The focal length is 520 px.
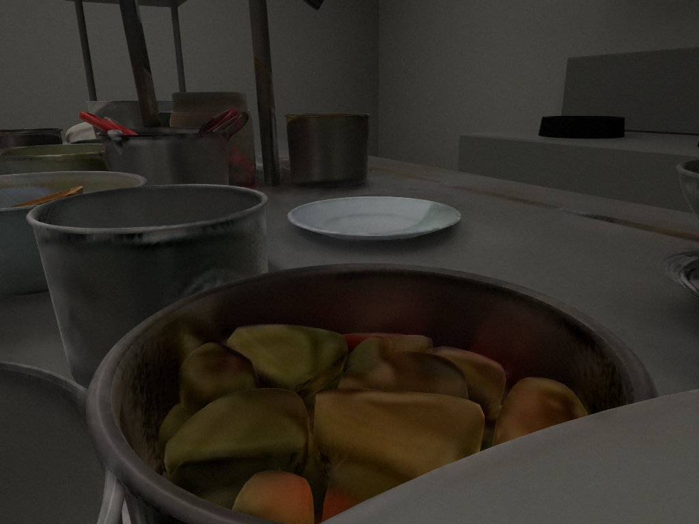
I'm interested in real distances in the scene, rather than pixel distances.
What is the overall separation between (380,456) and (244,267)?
7.05 inches

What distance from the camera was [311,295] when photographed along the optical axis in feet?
0.593

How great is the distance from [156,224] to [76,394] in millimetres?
251

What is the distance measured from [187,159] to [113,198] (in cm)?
29.2

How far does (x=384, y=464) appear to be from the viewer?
10.4 centimetres

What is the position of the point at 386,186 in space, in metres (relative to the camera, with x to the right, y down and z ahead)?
(0.062, -0.127, 0.877)

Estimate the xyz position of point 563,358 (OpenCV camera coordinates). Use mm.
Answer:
(59, 27, 144)

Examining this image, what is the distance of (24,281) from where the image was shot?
0.376 meters

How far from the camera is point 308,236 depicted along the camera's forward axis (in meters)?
0.572

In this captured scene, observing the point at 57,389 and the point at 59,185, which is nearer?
the point at 57,389

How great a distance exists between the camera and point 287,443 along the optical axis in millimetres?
113

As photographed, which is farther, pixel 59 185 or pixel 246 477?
pixel 59 185

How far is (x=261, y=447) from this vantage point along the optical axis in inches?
4.41

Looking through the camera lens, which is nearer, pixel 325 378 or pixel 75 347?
pixel 325 378

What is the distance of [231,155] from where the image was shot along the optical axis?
0.792m

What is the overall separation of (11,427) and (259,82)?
794 mm

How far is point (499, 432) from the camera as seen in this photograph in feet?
0.385
